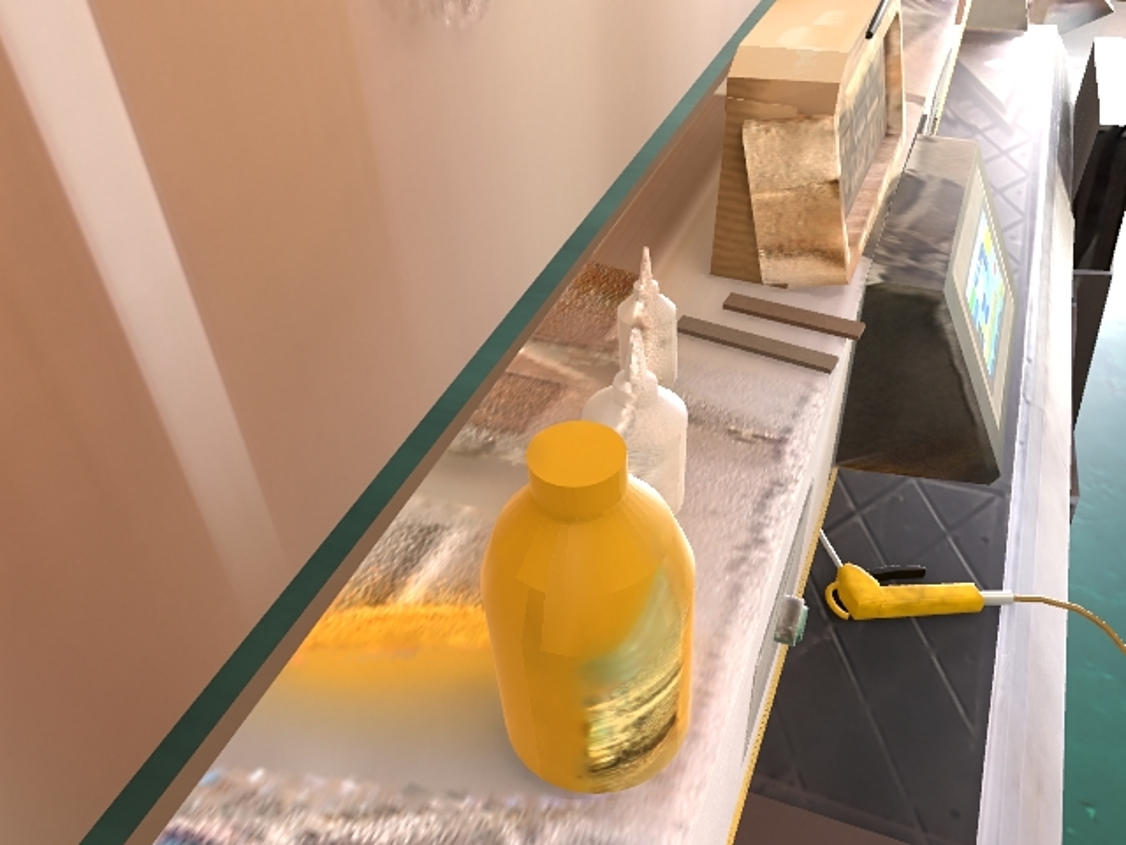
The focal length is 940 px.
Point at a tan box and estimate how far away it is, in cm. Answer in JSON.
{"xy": [827, 168], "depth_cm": 61.3}
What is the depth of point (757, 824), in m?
0.836
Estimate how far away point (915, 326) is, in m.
0.695
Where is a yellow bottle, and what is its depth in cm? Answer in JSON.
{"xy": [555, 627], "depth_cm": 31.9}
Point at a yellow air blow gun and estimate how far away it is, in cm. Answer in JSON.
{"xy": [889, 599], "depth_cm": 100.7}
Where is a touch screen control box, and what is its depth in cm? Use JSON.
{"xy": [913, 367], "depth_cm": 71.6}
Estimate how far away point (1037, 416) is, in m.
1.324
